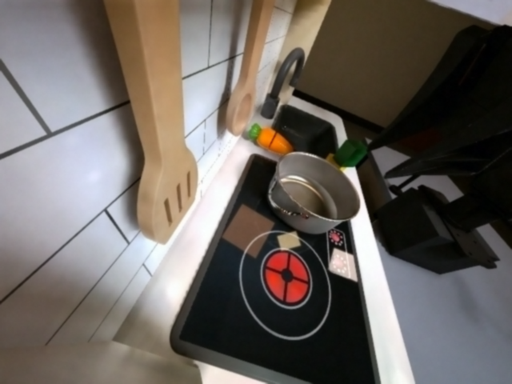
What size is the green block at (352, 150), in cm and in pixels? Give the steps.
Actual size ≈ 5.2 cm
Edge pixels: (339, 165), (360, 142)
Size in the image = √((360 - 339)² + (165 - 142)²) = 31 px
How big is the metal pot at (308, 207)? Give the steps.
Actual size ≈ 11.6 cm
Edge pixels: (271, 180), (359, 211)
Size in the image = √((359 - 271)² + (211 - 180)²) = 93 px
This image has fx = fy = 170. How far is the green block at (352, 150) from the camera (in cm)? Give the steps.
Distance = focal length × actual size / size in the image = 170 × 5.2 / 31 = 28.5 cm
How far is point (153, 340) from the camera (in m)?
0.129
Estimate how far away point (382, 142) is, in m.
0.217
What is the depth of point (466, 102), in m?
0.168
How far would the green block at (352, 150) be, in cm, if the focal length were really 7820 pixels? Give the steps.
Distance = focal length × actual size / size in the image = 7820 × 5.2 / 31 = 1311.7 cm
